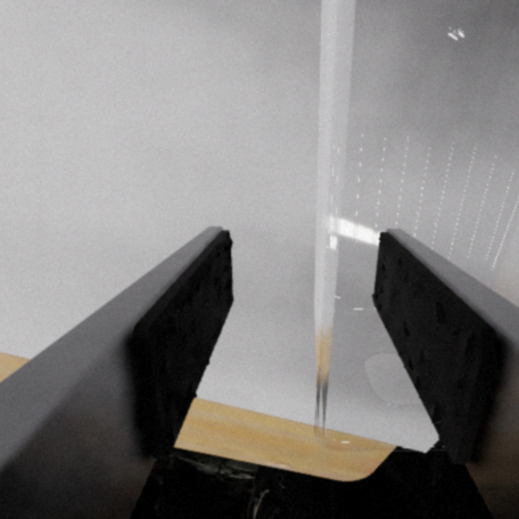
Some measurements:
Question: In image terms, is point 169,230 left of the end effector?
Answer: Yes.

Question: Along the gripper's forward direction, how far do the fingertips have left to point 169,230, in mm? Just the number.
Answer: 65

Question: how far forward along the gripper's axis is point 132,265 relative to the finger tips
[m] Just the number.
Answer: 0.069

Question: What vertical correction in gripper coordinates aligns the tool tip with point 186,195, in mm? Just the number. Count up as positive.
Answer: 12

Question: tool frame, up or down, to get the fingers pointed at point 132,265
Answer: down

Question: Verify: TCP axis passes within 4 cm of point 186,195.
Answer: No.

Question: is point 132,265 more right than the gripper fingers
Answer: No.

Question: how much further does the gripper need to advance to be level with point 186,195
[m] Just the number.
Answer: 0.061

